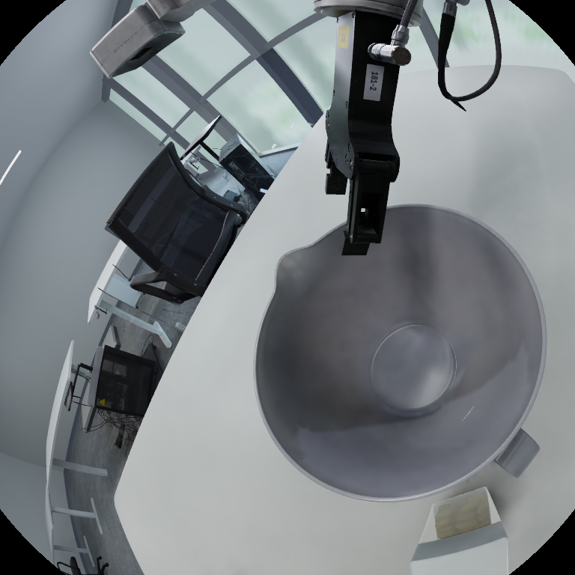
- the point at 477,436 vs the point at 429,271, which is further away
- I'd go with the point at 429,271.
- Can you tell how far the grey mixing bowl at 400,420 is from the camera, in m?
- Somewhere near 0.208 m.
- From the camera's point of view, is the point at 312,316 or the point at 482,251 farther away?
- The point at 312,316, it's more distant.
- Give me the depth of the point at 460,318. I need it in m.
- Depth: 0.203 m.
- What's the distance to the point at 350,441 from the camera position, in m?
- About 0.185 m from the camera.
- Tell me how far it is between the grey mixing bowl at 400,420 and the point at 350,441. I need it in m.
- The distance is about 0.062 m.
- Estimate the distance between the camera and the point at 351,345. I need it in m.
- Estimated at 0.265 m.
